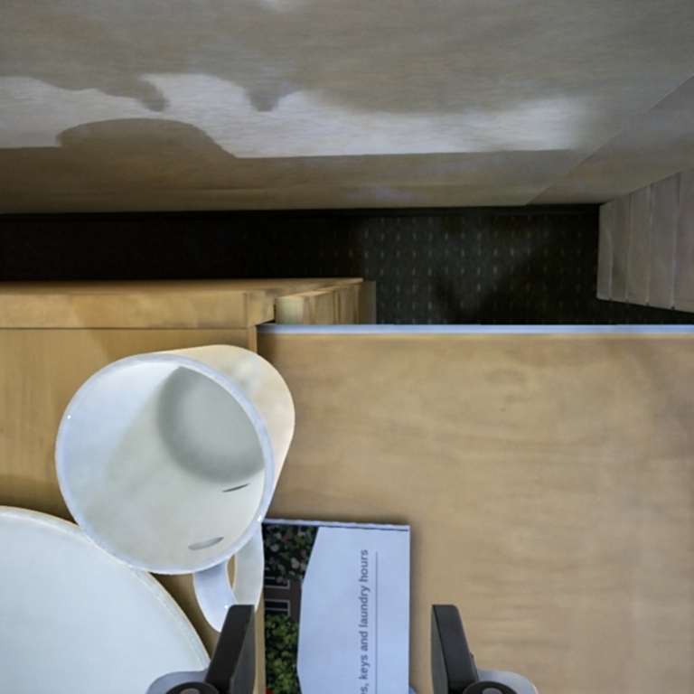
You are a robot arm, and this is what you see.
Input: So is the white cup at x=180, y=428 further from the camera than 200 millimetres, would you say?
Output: yes
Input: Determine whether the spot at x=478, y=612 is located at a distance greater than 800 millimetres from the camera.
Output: no
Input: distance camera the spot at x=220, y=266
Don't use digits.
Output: one thousand one hundred twenty-two millimetres
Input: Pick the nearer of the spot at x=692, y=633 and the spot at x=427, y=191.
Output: the spot at x=692, y=633
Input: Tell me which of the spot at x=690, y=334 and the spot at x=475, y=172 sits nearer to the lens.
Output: the spot at x=690, y=334
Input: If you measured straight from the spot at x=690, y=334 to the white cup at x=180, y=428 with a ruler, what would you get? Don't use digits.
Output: two hundred eighty-six millimetres
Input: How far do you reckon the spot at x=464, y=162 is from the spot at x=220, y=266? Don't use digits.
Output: six hundred thirty-eight millimetres
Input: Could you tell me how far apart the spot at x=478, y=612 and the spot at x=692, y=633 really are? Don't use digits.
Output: one hundred twenty-two millimetres
